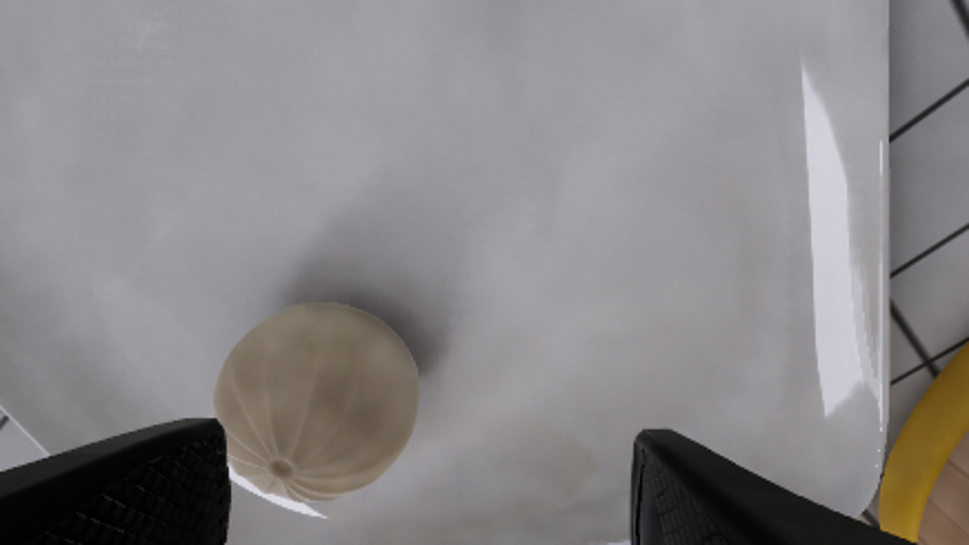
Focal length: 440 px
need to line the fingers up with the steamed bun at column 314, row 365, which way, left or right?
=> left
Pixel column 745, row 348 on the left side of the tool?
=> no
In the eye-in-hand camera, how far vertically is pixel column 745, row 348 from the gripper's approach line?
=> 0.010 meters up
